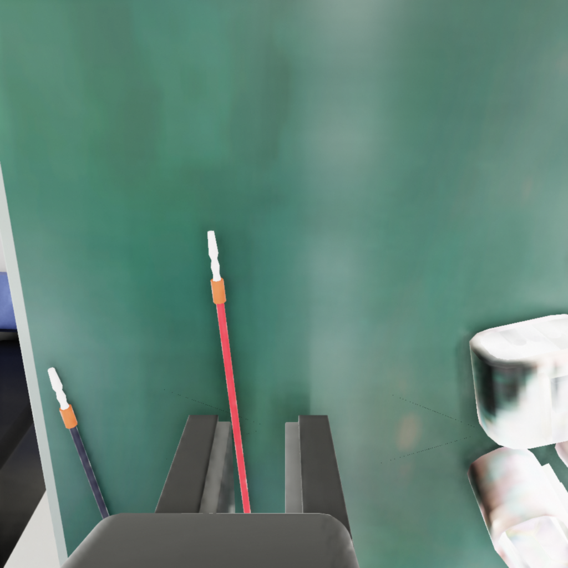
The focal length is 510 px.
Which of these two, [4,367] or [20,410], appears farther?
[4,367]

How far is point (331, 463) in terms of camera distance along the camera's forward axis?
3.92 inches

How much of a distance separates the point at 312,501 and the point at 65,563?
2.33 inches

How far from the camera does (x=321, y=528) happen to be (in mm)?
43

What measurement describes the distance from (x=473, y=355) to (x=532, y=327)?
1.7 cm

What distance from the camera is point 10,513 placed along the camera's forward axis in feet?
2.306

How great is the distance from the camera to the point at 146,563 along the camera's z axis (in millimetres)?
37

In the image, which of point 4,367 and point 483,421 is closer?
point 483,421

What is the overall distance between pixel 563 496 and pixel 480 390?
3.8 cm

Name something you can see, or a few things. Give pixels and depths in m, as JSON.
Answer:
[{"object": "black wire", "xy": [72, 424], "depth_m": 0.135}, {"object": "red wire", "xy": [218, 280], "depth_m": 0.121}]

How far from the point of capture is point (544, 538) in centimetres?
12.7

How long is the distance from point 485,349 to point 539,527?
0.155ft

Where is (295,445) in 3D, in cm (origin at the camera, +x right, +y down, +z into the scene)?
(0.2, 3.4, 10.6)

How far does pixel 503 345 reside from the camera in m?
0.122

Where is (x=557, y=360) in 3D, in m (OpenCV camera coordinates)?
(0.060, 0.017, 0.111)

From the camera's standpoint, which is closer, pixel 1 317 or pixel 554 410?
pixel 554 410

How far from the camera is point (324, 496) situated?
0.301 ft

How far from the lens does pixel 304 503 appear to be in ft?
0.296
